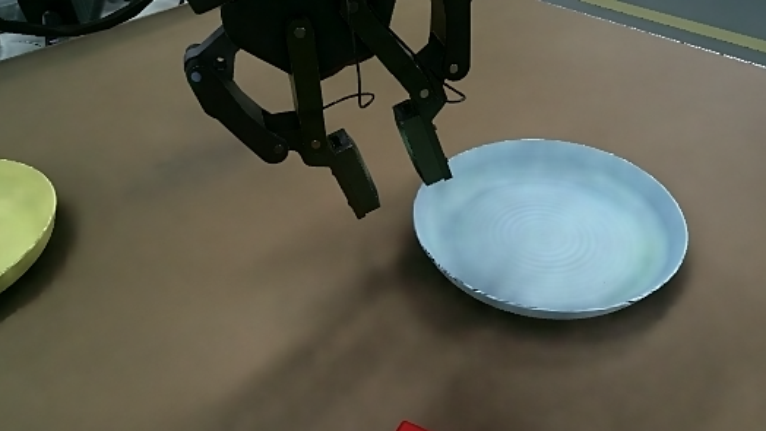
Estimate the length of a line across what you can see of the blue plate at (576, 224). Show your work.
Physical size ≈ 18.6 cm
Opposite edges: (412, 216), (686, 241)
Apparent size = √((686 - 412)² + (241 - 216)²) = 275 px
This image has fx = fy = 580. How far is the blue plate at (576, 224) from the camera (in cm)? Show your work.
Distance = focal length · physical size / apparent size = 580 · 18.6 / 275 = 39.2 cm
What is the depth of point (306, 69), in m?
0.264
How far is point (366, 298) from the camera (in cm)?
38.0
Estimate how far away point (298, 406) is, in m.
0.323
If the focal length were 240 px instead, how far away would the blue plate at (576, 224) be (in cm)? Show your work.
Distance = focal length · physical size / apparent size = 240 · 18.6 / 275 = 16.2 cm
